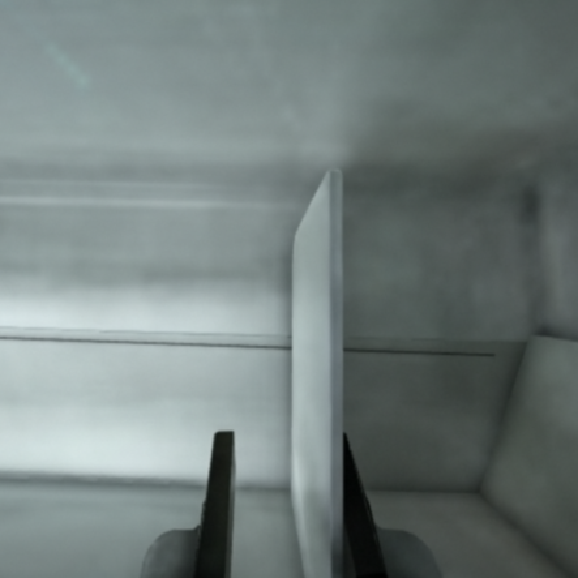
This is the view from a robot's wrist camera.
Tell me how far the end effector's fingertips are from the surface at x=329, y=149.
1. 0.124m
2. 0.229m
1.
